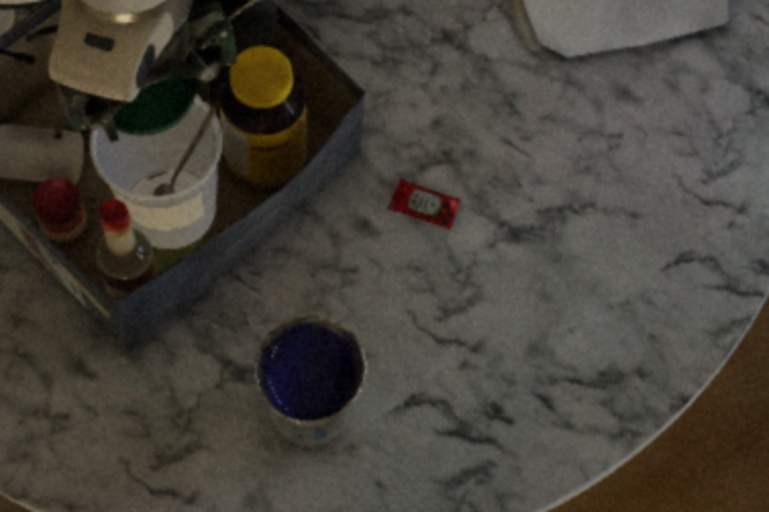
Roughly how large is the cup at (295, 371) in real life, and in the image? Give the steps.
Real size ~ 9.3 cm
Opposite edges: (257, 353), (354, 400)
Size in the image = sqrt((354 - 257)**2 + (400 - 353)**2) = 108 px
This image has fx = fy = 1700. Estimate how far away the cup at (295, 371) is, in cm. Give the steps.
Distance = focal length * real size / size in the image = 1700 * 9.3 / 108 = 146.4 cm
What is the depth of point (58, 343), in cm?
157.5
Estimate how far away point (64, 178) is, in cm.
160.0
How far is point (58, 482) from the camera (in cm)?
152.7
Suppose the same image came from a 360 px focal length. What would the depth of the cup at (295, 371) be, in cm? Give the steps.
Distance = focal length * real size / size in the image = 360 * 9.3 / 108 = 31.0 cm
